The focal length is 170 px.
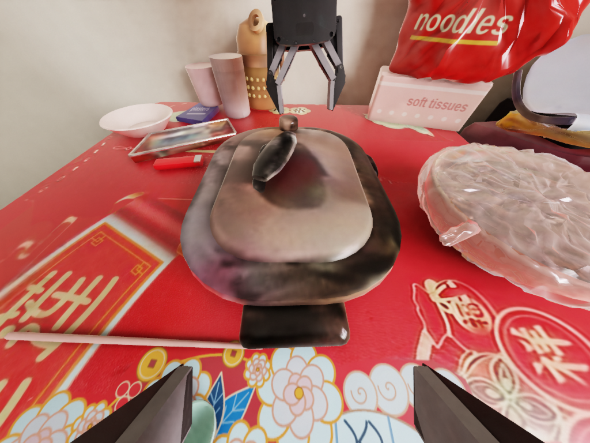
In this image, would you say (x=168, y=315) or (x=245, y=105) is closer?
(x=168, y=315)

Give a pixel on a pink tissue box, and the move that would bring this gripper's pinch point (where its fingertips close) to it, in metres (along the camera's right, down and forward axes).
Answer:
(432, 103), offset (0.310, -0.349, 0.292)

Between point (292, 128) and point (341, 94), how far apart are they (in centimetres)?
40.5

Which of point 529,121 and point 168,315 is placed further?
point 529,121

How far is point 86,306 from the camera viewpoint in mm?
172

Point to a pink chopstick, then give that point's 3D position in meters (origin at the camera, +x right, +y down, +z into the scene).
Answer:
(122, 339), at (-0.152, 0.104, 0.151)

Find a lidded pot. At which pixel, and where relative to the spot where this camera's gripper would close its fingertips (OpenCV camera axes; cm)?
(285, 305), offset (-1.1, -1.7, 2.7)

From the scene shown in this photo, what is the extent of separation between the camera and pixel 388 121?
17.44 inches

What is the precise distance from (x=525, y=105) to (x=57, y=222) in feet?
2.866

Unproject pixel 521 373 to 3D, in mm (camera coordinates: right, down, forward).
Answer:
(193, 129, 146)

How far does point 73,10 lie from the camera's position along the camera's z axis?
39.4cm

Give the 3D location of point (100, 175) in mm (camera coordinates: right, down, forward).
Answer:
(-336, -79, 296)

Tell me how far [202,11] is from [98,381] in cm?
66.7

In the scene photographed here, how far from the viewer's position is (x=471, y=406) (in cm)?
6.1

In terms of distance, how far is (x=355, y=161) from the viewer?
0.221 meters

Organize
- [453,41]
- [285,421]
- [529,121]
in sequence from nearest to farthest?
[285,421] < [453,41] < [529,121]

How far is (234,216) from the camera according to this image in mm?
150

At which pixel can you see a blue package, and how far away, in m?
(199, 113), 0.432 m

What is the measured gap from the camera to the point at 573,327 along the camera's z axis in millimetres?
167

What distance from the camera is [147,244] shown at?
0.708 ft

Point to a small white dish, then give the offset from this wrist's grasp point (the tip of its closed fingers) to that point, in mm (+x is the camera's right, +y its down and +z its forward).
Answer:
(129, 123), offset (-393, -309, 304)

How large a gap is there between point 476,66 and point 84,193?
2.350 ft
